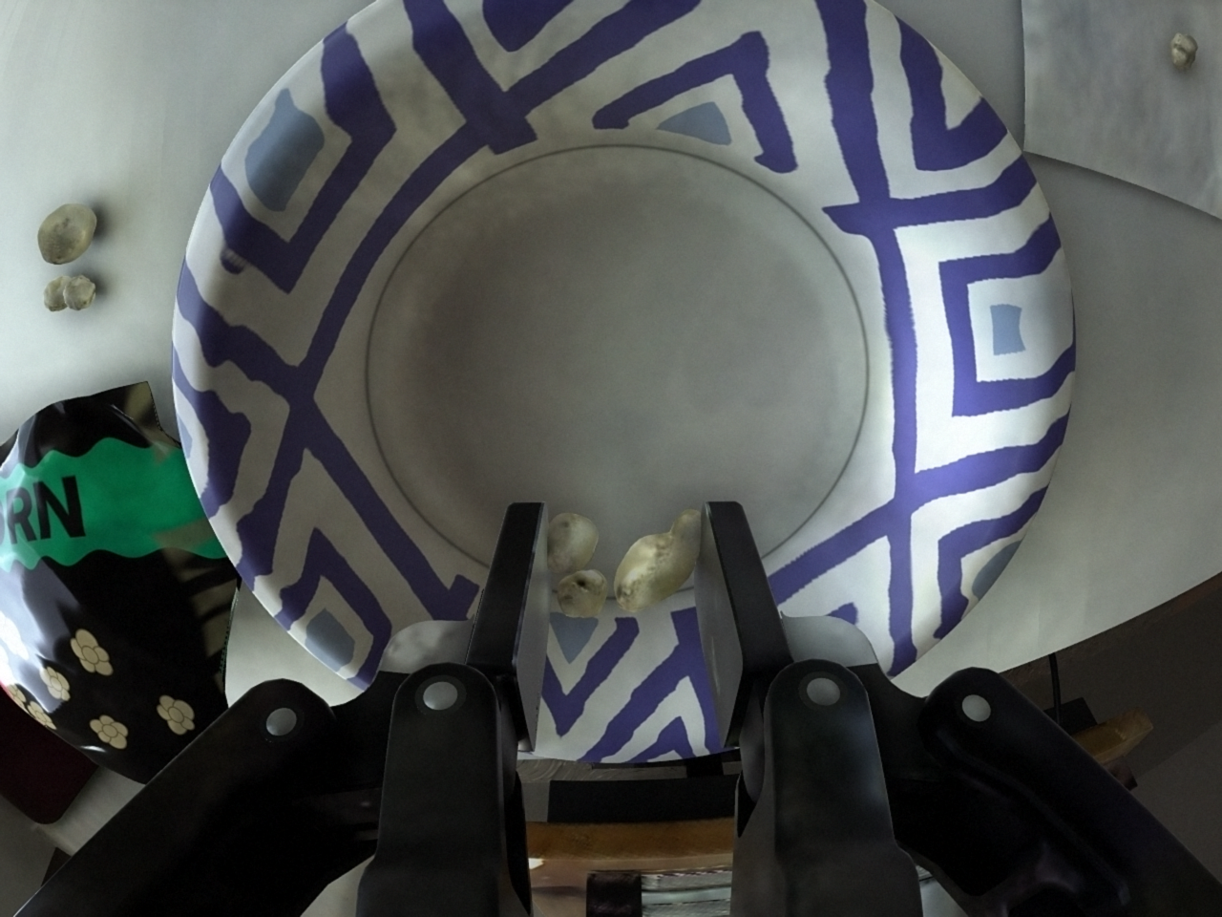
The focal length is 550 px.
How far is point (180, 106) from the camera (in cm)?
6.9
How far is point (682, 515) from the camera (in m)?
0.097
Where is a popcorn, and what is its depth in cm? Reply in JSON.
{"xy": [667, 561], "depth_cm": 9.2}
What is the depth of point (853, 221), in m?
0.077
